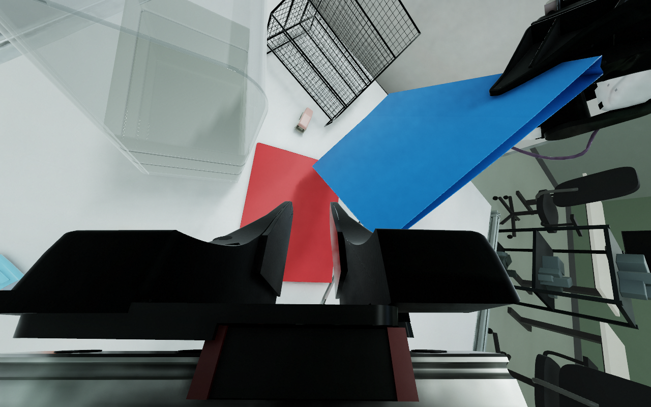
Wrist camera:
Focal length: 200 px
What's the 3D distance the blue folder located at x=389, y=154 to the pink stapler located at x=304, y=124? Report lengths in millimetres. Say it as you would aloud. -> three hundred eighteen millimetres
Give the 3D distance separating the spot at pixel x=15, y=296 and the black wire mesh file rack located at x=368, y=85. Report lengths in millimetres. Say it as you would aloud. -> five hundred eighty-two millimetres
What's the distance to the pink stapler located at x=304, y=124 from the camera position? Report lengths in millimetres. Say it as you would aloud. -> five hundred twenty millimetres
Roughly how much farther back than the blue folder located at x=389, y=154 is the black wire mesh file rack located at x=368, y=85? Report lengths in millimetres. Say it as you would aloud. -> two hundred twenty-four millimetres
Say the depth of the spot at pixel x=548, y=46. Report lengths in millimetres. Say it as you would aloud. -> one hundred ninety-two millimetres
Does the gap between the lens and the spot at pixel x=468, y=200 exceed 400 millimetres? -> yep
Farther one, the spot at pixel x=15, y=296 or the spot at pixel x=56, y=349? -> the spot at pixel x=56, y=349
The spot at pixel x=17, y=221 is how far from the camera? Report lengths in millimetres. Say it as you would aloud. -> two hundred eighty-nine millimetres
